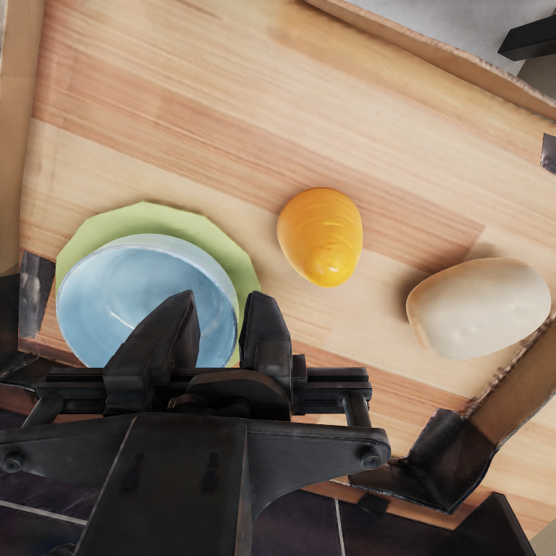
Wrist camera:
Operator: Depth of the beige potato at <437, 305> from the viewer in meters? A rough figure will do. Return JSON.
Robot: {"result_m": 0.15}
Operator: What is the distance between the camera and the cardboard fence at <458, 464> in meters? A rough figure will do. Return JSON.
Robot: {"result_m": 0.21}
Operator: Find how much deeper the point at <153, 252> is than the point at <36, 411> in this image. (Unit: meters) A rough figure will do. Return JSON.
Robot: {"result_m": 0.06}
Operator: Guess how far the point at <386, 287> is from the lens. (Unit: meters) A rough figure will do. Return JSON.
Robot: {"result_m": 0.18}
